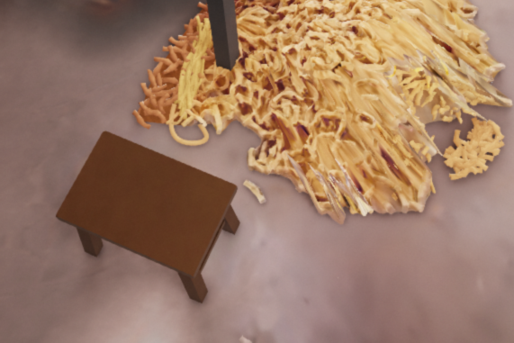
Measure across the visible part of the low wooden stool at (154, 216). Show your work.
Physical size: about 30.8 cm
Endpoints: (75, 181), (215, 243)
Size in pixels = sqrt((215 - 75)^2 + (243 - 181)^2) = 153 px
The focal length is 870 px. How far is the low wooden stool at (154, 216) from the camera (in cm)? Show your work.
Distance = focal length * physical size / size in pixels = 870 * 30.8 / 153 = 175.1 cm
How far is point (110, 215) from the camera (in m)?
1.702
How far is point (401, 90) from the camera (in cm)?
194.2
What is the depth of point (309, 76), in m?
1.943
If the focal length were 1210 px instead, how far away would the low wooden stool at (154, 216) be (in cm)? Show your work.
Distance = focal length * physical size / size in pixels = 1210 * 30.8 / 153 = 243.6 cm
